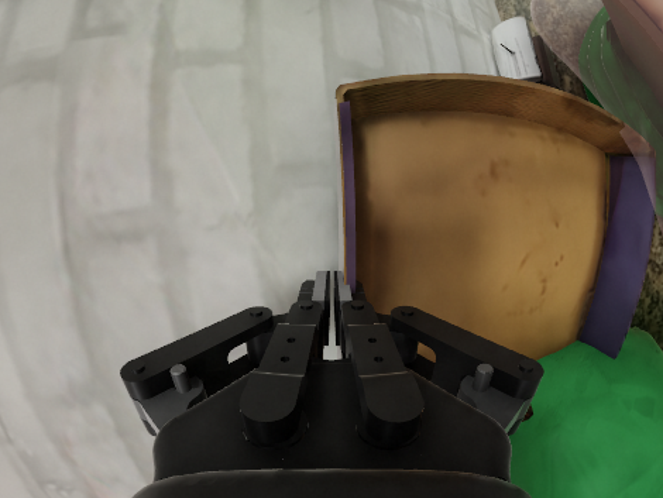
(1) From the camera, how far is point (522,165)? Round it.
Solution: 18 centimetres.
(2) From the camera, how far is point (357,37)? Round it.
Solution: 20 centimetres.
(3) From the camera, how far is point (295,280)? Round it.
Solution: 19 centimetres.
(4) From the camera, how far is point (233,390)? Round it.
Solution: 7 centimetres.
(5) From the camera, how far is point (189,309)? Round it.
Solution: 16 centimetres.
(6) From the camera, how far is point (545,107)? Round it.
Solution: 14 centimetres.
